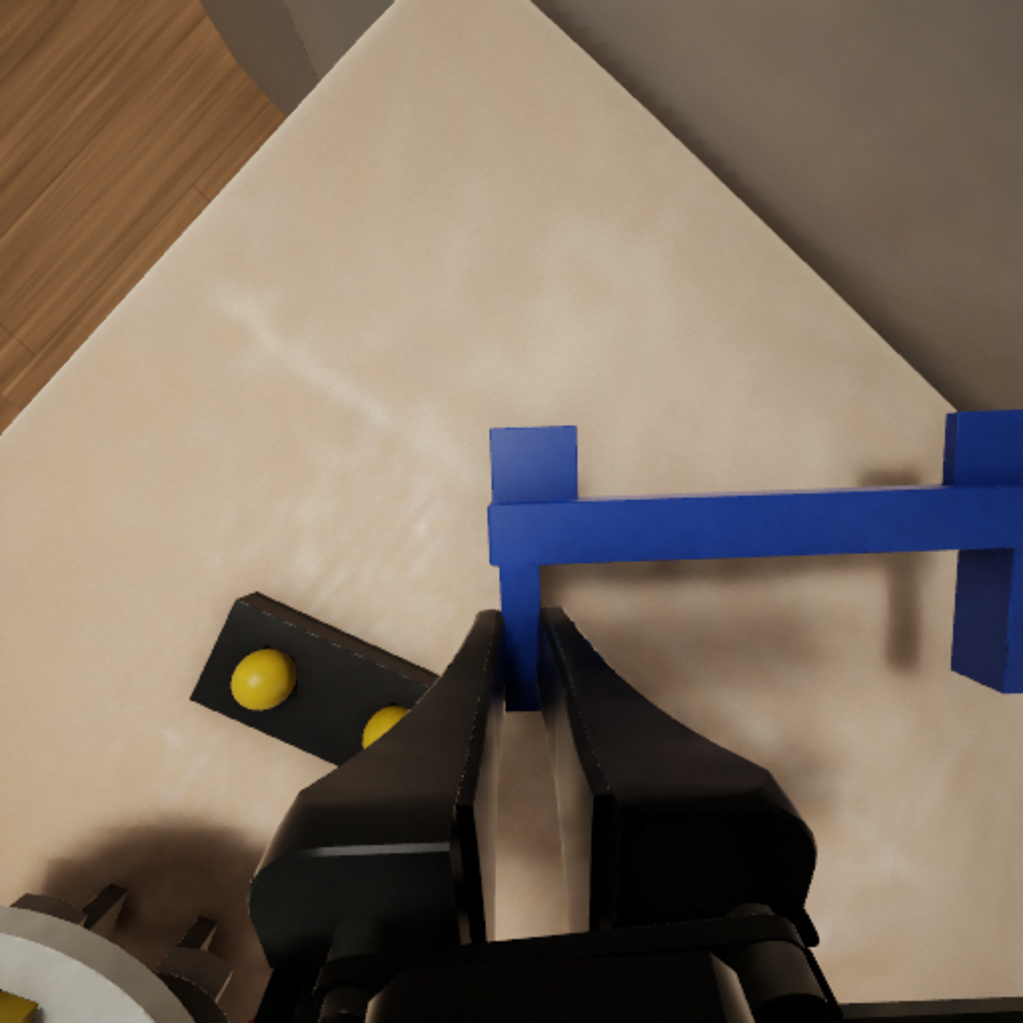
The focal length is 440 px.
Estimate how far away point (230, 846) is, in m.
0.154
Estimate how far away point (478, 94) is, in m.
0.151
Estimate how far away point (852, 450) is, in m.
0.156
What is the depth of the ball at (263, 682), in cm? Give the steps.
Actual size ≈ 1.7 cm
Endpoints: (263, 649), (263, 709)
Size in pixels = 709 - 649 = 60 px
Depth = focal length · actual size / size in pixels = 440 · 1.7 / 60 = 12.5 cm
